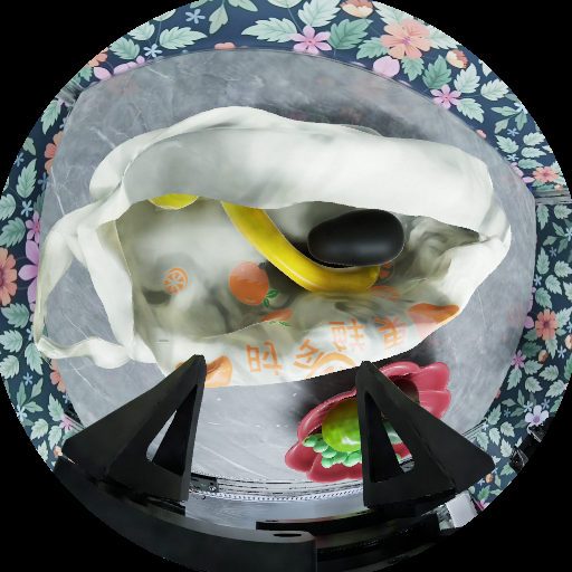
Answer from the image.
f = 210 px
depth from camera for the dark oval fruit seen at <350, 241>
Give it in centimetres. 16 cm
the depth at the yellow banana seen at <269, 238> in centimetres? 17 cm
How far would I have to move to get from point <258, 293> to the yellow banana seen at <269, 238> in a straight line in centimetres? 6 cm
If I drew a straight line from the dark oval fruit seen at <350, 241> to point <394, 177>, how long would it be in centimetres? 7 cm
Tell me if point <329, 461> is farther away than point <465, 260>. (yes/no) yes
